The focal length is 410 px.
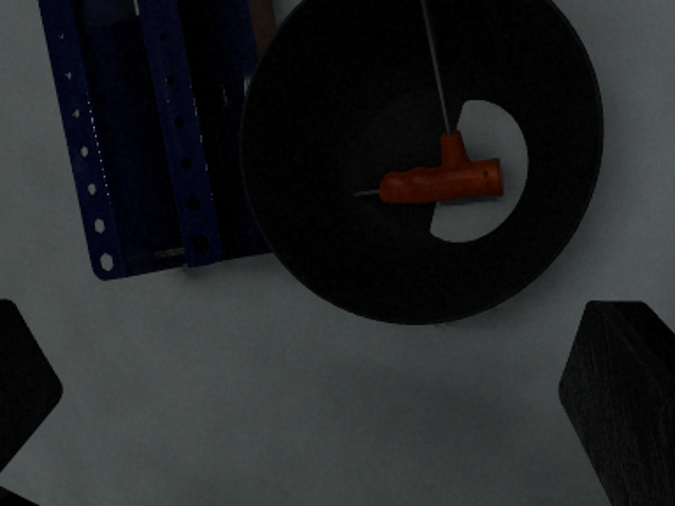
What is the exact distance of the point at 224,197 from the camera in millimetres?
266

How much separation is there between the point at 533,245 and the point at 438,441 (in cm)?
14.4

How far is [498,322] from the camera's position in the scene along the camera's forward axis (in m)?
0.234

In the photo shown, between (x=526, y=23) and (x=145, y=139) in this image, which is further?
(x=145, y=139)

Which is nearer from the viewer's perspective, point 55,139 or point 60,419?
point 55,139

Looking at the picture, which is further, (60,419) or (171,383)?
(60,419)

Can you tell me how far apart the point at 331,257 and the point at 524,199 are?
115mm

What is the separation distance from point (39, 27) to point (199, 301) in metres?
0.265

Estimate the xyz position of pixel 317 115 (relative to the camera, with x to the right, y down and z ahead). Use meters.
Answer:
(-0.011, -0.084, 0.251)

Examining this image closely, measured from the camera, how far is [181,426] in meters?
0.353

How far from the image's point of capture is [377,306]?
0.217 meters

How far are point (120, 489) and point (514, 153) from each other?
43.4 cm

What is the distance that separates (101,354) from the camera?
378 mm

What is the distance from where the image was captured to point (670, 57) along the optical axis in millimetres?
184

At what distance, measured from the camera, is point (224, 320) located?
32.4 centimetres

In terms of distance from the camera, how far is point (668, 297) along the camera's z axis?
0.187m

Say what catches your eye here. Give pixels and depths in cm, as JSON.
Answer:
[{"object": "orange handled wrench", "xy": [415, 187], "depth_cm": 23.3}]

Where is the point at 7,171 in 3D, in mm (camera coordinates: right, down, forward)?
(-295, -74, 395)
